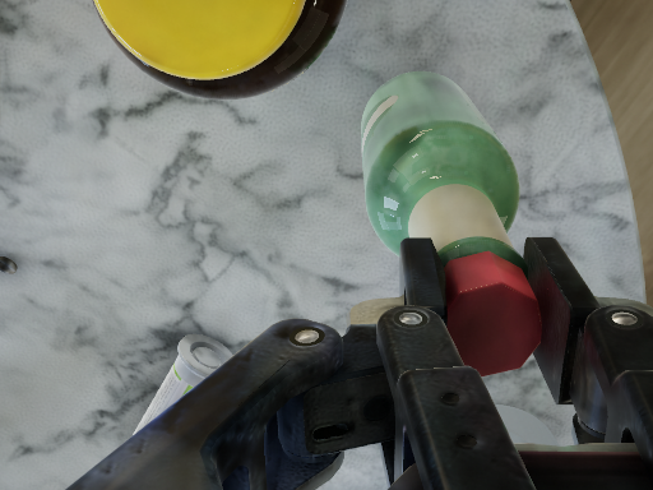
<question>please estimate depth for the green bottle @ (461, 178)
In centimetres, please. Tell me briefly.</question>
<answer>Somewhere near 20.7 cm.</answer>
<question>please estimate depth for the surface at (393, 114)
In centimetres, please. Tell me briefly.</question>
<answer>Somewhere near 24.9 cm.</answer>
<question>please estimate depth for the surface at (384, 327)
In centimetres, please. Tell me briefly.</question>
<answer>Somewhere near 12.4 cm.</answer>
